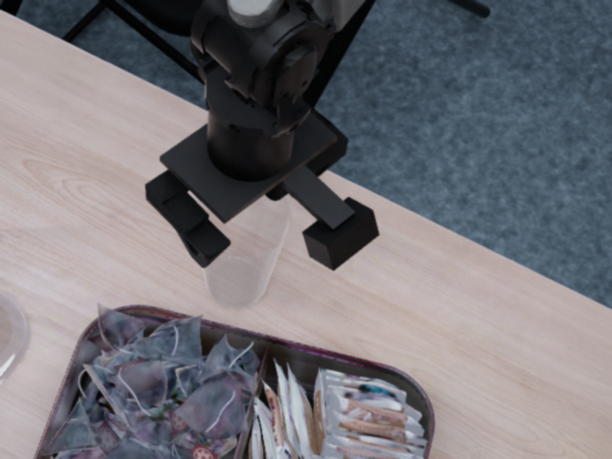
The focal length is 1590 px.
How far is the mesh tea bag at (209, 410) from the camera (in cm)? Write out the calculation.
Real span: about 4.1 cm
Opposite edges: (200, 384), (220, 439)
Span in the image = sqrt((220 - 200)^2 + (439 - 384)^2) = 59 px
Distance from the camera = focal length * real span / span in the image = 1590 * 4.1 / 59 = 110.5 cm
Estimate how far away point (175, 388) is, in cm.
111.5
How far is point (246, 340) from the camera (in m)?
1.133
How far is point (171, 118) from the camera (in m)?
1.296
